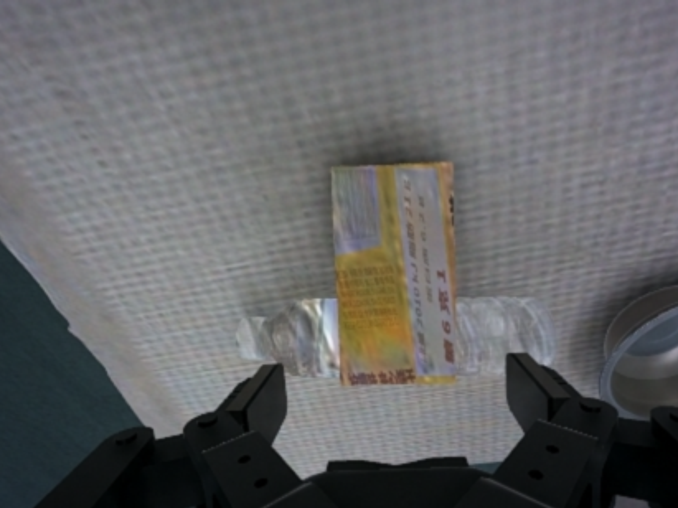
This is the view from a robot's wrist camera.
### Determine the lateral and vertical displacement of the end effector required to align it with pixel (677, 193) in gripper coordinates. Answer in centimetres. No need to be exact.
19 centimetres right; 8 centimetres up.

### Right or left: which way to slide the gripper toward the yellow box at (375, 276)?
Left.

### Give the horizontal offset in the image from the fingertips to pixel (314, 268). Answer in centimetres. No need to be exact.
6 centimetres left.

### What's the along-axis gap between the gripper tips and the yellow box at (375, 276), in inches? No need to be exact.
~3 inches.

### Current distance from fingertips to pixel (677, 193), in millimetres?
~232 millimetres.

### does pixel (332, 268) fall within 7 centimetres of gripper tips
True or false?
False.

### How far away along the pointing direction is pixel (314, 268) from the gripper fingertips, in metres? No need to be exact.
~0.13 metres.

